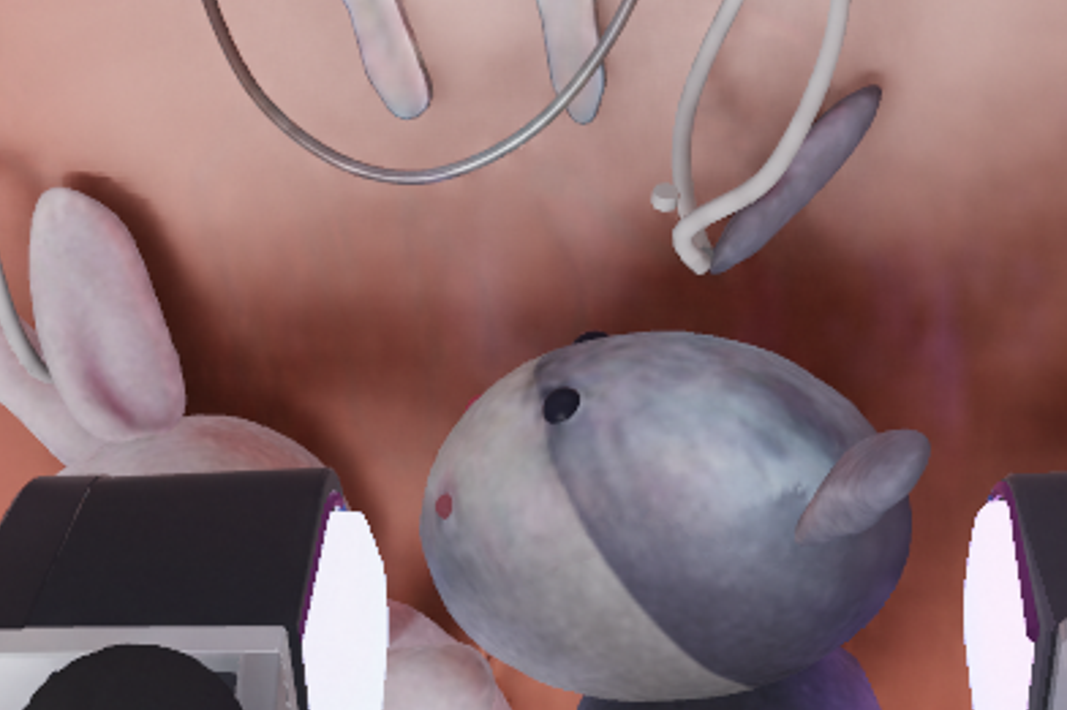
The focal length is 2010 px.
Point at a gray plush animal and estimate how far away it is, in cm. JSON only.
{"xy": [551, 542], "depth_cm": 17.3}
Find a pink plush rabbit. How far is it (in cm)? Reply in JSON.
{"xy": [99, 387], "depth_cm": 21.4}
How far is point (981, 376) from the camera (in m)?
0.211
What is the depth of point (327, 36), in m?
0.207
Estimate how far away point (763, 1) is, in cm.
19.8
